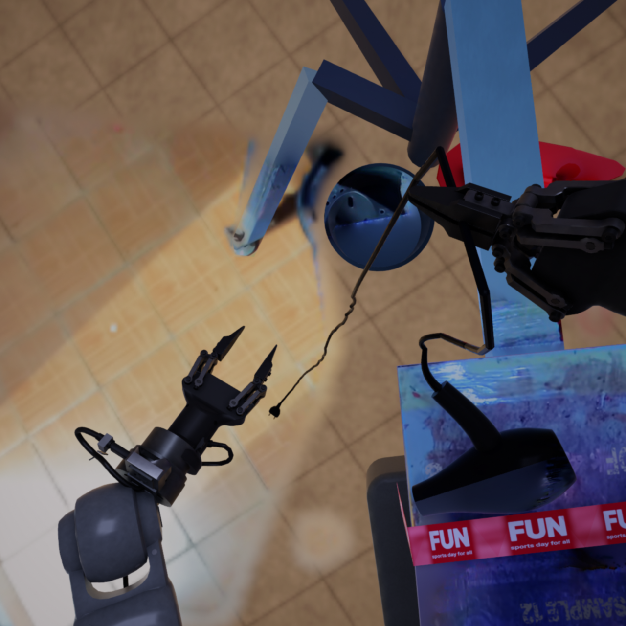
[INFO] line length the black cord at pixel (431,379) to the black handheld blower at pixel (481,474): 0.11 m
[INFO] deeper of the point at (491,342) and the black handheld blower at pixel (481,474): The black handheld blower at pixel (481,474)
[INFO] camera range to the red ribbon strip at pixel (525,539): 0.57 m
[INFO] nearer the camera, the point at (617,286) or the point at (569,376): The point at (617,286)
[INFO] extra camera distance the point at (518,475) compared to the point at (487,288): 0.23 m
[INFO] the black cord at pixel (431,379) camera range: 0.55 m
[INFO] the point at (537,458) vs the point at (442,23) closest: The point at (537,458)
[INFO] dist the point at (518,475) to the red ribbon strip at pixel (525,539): 0.13 m
